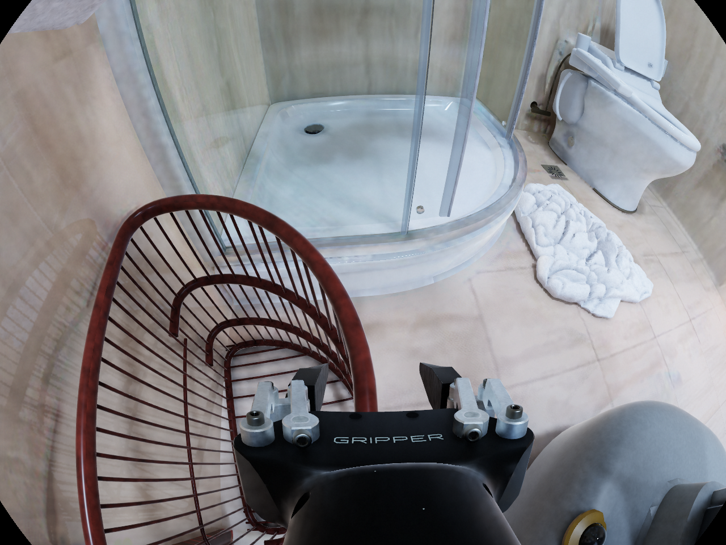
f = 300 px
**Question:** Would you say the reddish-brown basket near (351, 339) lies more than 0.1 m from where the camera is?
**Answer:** yes

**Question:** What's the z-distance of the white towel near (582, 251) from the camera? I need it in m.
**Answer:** It's about 0.691 m away.

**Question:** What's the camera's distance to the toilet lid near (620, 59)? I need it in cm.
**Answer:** Its depth is about 58.6 cm.

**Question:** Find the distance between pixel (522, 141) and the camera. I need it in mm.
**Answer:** About 1180 mm from the camera.

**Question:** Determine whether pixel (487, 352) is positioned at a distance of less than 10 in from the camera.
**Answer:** no

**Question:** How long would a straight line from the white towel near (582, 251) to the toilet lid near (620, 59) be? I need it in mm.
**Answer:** roughly 806 mm

